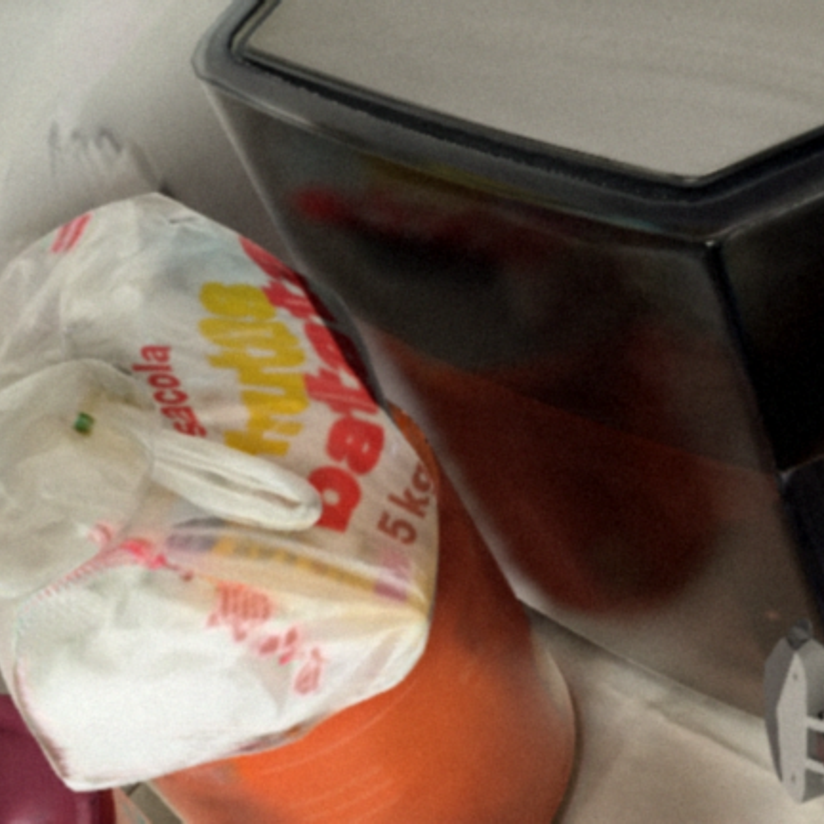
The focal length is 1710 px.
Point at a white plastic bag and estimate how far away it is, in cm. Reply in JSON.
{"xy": [147, 628], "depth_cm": 66.0}
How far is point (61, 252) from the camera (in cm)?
73.3
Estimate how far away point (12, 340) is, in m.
0.702
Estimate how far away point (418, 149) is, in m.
0.638
